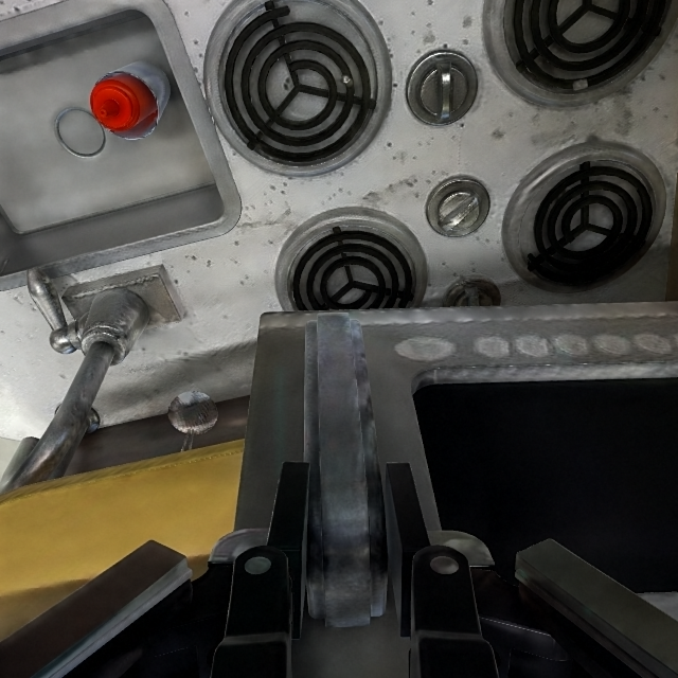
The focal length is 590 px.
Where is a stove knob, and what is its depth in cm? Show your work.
Location: (460, 201)
Edges: (437, 210), (479, 210)
Apparent size = 479 − 437 = 42 px
Real size ≈ 3.4 cm
Distance = focal length × real size / apparent size = 590 × 3.4 / 42 = 47.8 cm
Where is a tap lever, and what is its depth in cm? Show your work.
Location: (42, 298)
Edges: (35, 267), (70, 353)
Apparent size = √((70 − 35)² + (353 − 267)²) = 93 px
Real size ≈ 7.5 cm
Distance = focal length × real size / apparent size = 590 × 7.5 / 93 = 47.6 cm
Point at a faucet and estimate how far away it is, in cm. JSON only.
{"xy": [89, 378], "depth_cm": 42.0}
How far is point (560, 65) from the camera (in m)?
0.41
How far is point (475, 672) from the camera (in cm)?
7.7
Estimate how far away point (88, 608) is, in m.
0.09
